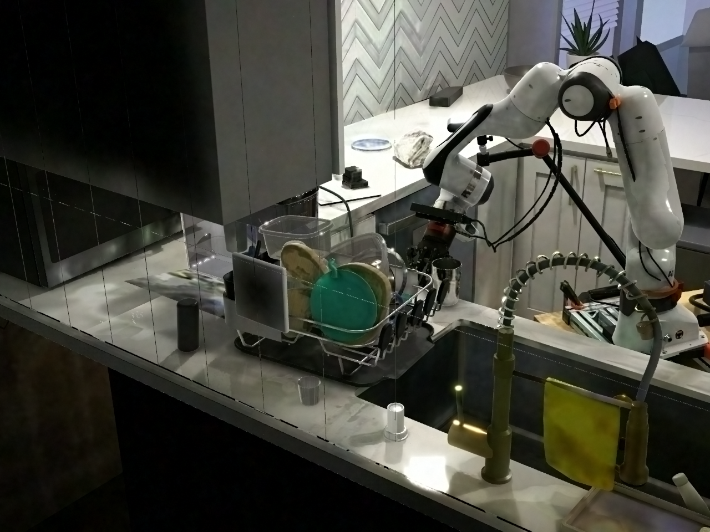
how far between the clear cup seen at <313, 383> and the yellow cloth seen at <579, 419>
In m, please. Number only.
0.55
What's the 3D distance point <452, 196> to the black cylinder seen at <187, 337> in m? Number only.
0.79
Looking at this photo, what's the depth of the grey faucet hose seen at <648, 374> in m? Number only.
1.31
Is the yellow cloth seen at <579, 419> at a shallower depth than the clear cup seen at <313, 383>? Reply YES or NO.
YES
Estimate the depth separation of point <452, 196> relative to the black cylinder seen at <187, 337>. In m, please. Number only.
0.40
